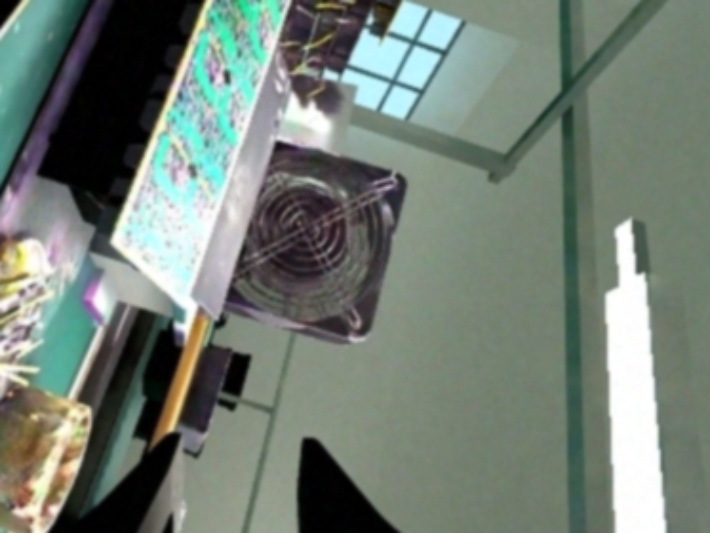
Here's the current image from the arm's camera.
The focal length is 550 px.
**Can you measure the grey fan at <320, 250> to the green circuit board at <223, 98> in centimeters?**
20.9 centimetres

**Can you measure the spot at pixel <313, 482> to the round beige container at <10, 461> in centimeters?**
31.3 centimetres

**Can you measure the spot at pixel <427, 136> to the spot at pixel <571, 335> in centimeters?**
68.5 centimetres

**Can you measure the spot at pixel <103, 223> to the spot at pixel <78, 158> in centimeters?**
3.7 centimetres

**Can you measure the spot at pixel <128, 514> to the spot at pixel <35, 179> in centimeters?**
26.7 centimetres

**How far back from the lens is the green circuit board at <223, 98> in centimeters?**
35.9 centimetres

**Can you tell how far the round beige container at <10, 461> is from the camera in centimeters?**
30.5 centimetres

